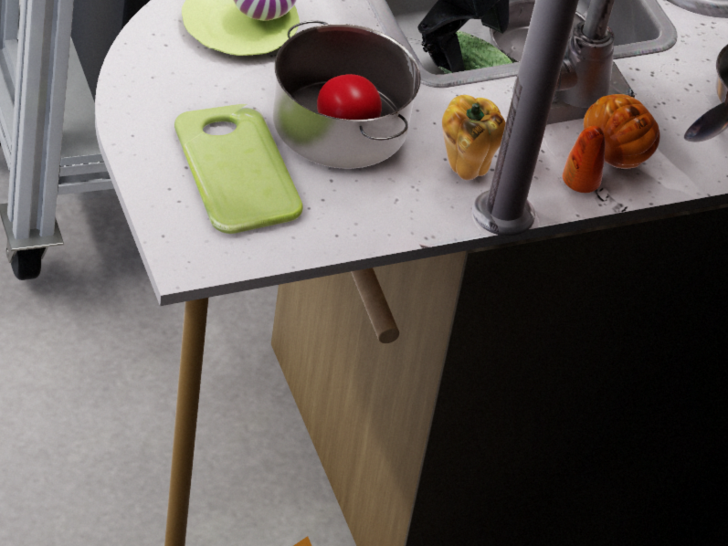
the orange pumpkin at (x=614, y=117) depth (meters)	1.7
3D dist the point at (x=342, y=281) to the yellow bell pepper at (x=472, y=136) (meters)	0.4
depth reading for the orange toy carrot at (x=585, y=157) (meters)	1.7
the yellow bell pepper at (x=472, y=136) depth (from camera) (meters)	1.7
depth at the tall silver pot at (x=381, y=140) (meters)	1.7
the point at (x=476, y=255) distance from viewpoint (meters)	1.7
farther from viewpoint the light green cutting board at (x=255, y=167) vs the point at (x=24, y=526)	point at (x=24, y=526)
